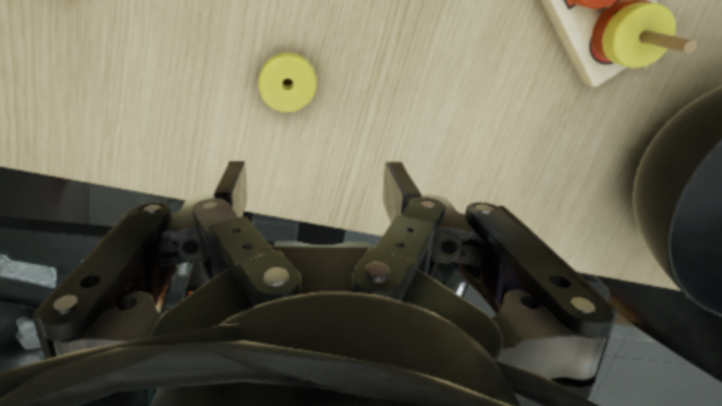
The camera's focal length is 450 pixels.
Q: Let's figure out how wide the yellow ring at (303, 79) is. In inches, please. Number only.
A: 1.4
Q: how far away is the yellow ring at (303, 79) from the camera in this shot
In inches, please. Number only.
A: 11.0
